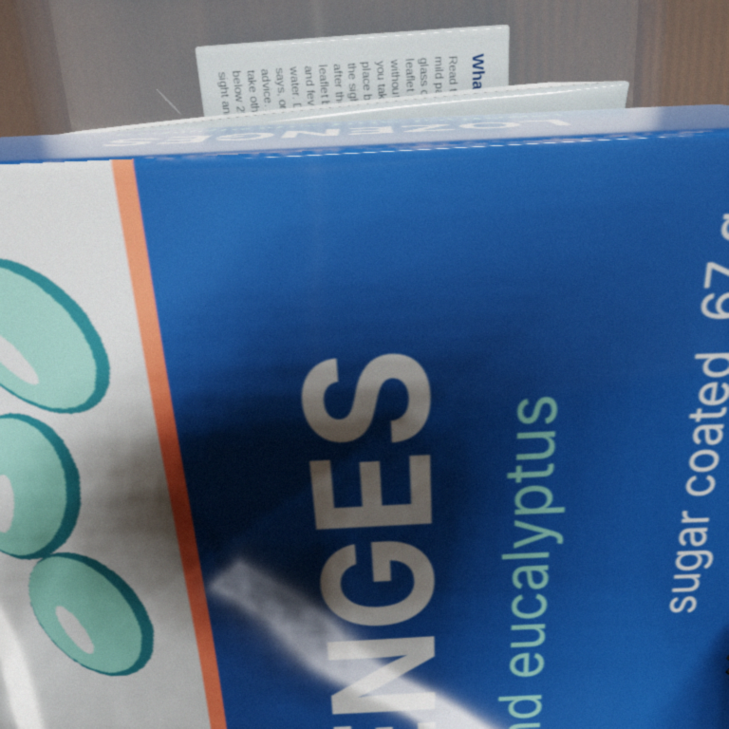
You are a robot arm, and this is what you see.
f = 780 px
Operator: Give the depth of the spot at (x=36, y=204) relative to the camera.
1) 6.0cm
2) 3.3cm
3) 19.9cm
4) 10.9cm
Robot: 1
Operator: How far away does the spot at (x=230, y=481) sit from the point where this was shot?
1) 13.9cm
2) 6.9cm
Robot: 2
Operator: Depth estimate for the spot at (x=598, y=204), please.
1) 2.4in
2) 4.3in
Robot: 1
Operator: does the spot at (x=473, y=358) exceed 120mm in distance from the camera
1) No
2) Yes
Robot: 1
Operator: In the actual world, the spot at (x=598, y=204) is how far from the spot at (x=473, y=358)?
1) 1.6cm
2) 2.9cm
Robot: 1
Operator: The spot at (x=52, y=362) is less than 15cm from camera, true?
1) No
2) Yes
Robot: 2
